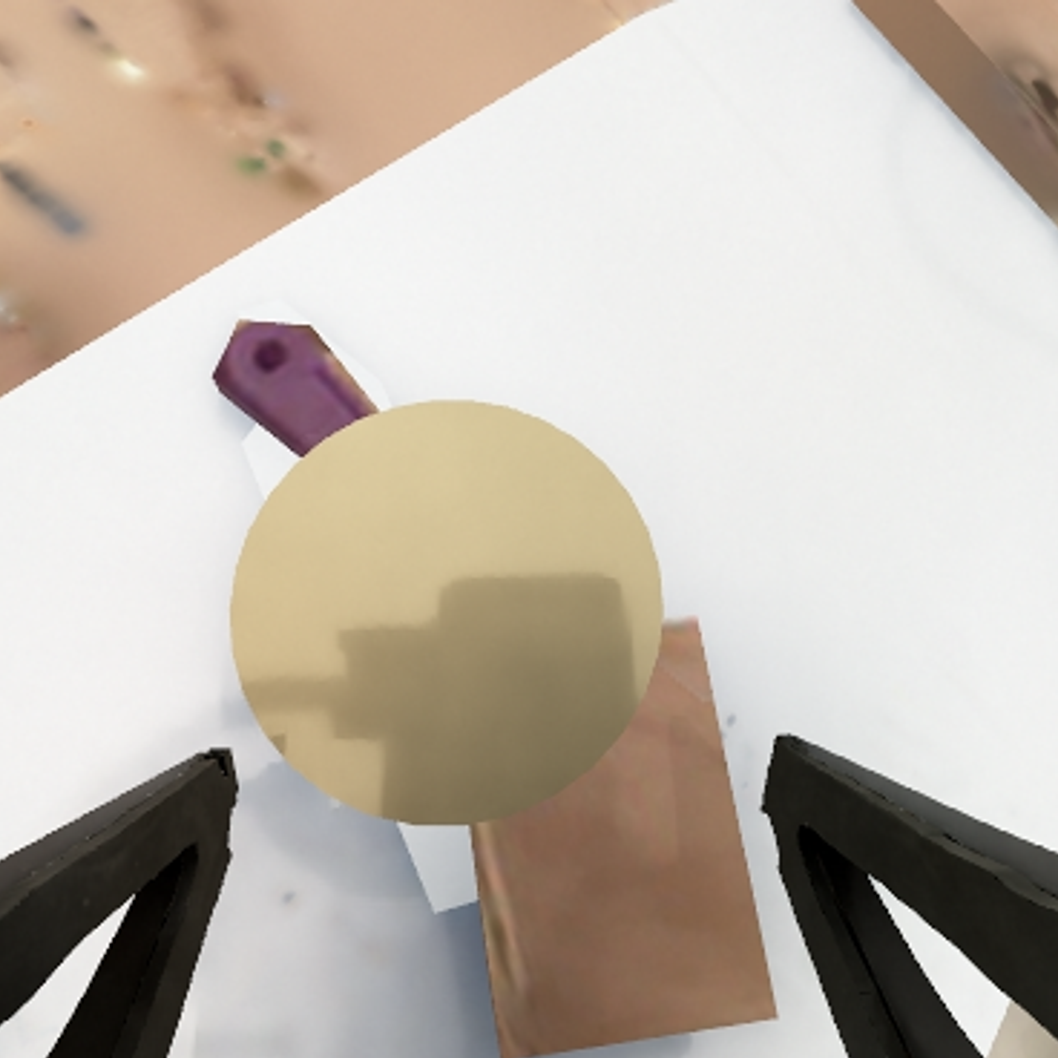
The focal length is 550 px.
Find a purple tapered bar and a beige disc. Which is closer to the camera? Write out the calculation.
Purple tapered bar: at (320, 398), depth ≈ 16.3 cm
Beige disc: at (467, 527), depth ≈ 13.1 cm
Comparison: 13.1 < 16.3
Answer: beige disc
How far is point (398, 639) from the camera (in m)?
0.123
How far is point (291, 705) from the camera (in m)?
0.119
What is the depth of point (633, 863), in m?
0.136
